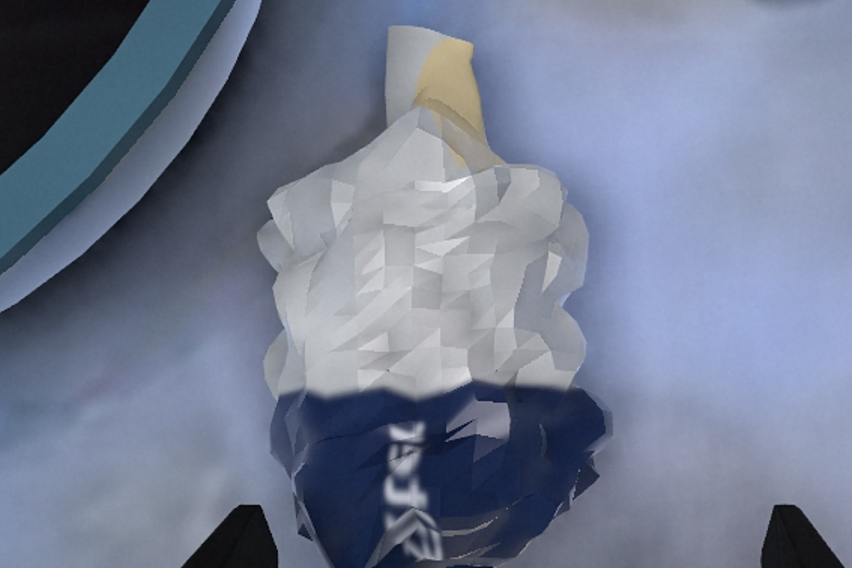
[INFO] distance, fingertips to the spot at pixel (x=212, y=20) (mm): 81
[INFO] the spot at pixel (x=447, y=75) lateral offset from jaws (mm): 15 to the left
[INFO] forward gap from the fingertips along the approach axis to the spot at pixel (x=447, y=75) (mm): 80
